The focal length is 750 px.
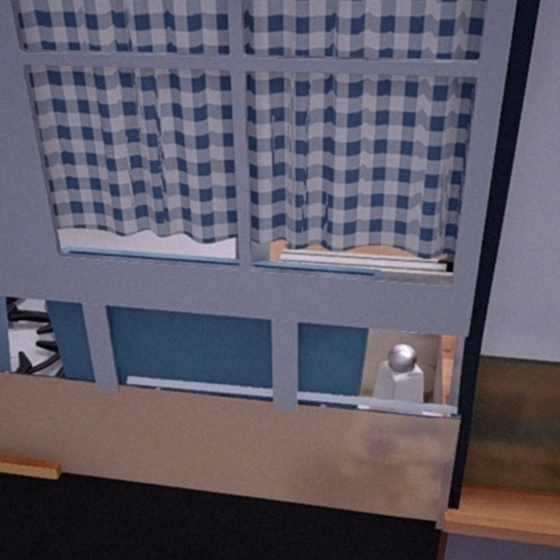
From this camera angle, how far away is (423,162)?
17.99 inches

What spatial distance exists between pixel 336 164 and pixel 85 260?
18.8 cm

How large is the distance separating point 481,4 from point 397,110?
7.3 centimetres

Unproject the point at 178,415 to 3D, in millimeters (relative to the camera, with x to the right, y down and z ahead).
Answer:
(-79, 106, 579)

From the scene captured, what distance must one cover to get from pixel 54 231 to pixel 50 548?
1.129 feet

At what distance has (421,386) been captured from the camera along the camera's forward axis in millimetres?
645

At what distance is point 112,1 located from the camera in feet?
1.463

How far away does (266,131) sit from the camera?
1.522ft

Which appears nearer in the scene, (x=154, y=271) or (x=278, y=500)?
(x=154, y=271)

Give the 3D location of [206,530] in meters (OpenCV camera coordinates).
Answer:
(-0.064, 0.218, 0.642)

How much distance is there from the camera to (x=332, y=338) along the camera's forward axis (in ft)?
1.713

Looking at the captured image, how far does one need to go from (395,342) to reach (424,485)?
0.898ft

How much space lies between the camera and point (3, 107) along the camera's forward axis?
0.471 meters

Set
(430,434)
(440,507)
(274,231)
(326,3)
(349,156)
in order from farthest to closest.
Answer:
(440,507) → (430,434) → (274,231) → (349,156) → (326,3)

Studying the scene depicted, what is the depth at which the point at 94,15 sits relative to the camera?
446 mm

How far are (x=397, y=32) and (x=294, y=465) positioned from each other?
33.1 centimetres

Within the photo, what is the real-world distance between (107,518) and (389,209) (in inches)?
15.12

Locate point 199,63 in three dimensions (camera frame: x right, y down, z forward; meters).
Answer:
(-0.047, -0.126, 0.435)

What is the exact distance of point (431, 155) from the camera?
452mm

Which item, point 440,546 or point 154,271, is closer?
point 154,271

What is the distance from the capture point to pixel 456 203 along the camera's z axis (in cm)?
47.3

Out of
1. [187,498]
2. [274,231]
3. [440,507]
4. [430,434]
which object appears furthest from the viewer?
[187,498]

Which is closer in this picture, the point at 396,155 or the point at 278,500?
the point at 396,155
